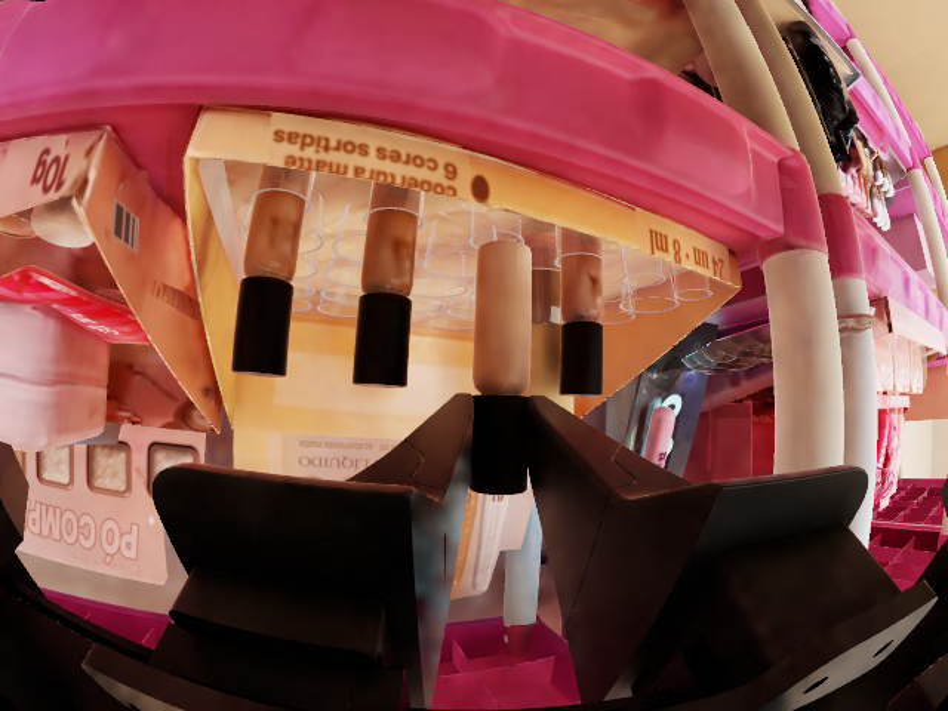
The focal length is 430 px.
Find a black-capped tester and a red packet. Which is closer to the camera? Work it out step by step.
Black-capped tester: at (495, 325), depth ≈ 10.3 cm
Red packet: at (126, 325), depth ≈ 14.0 cm
Depths: 10.3 < 14.0
Closer to the camera: black-capped tester
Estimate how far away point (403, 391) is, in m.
0.260
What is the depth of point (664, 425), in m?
0.287
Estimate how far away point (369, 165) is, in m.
0.099
